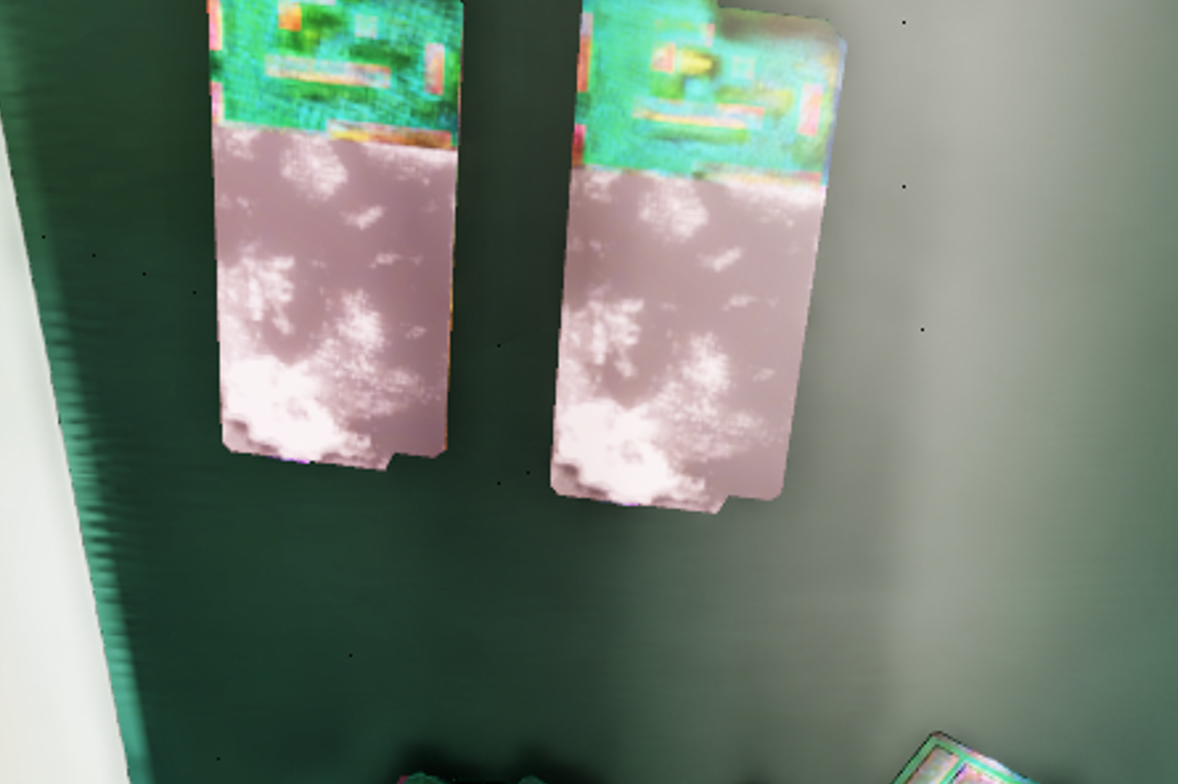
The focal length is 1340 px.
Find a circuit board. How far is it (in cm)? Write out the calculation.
Location: (747, 99)
Opposite edges: (569, 212), (820, 229)
Size in pixels = √((820 - 569)² + (229 - 212)²) = 252 px
Actual size ≈ 3.9 cm
Depth = focal length · actual size / size in pixels = 1340 · 3.9 / 252 = 20.7 cm
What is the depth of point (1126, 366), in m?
0.214
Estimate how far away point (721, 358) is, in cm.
21.8
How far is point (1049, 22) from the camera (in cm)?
19.5
